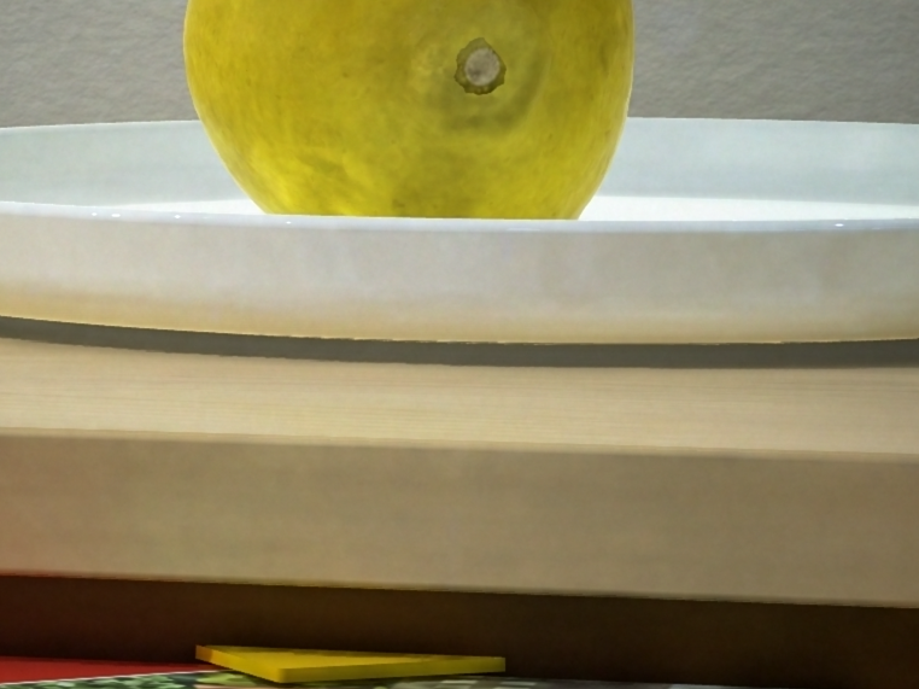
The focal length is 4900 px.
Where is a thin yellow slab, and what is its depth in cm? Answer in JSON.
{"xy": [297, 665], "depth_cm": 59.1}
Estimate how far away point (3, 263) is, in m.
0.703
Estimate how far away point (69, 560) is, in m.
0.603
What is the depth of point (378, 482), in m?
0.593
